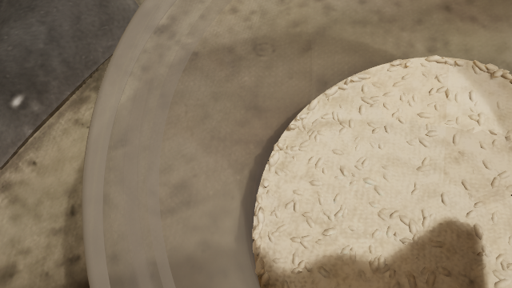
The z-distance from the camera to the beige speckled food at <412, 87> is 133 mm.
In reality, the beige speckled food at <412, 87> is 24 mm wide.
